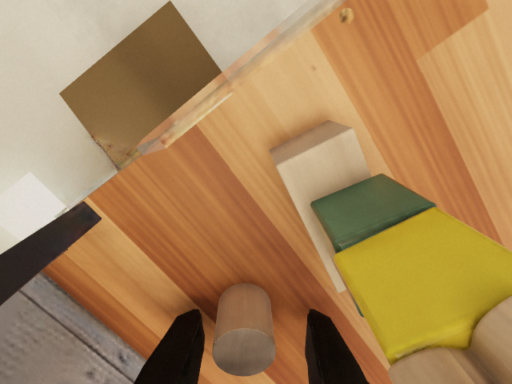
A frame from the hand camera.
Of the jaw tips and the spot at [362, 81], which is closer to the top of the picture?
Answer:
the spot at [362, 81]
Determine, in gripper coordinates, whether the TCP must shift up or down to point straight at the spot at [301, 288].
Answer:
up
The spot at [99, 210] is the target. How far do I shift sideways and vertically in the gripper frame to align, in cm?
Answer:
7.2 left and 5.8 up
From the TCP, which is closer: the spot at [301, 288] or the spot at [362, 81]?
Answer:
spot at [301, 288]
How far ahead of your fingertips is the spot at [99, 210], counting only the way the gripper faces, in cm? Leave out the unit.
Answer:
1.2
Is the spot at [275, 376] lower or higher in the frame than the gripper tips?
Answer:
lower
